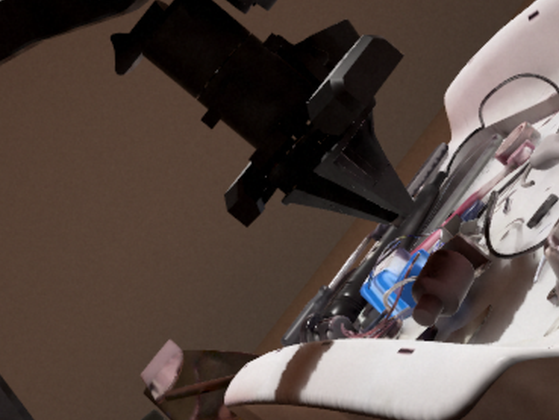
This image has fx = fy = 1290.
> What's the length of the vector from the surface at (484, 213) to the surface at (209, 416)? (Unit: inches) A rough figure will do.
62
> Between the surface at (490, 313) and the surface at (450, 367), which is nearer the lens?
surface at (450, 367)
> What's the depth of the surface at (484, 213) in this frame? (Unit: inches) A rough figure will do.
41
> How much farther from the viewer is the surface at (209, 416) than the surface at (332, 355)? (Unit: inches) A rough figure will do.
69
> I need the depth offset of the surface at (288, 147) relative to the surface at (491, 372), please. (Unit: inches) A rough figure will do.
12
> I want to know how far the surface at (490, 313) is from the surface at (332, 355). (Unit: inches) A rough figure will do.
4
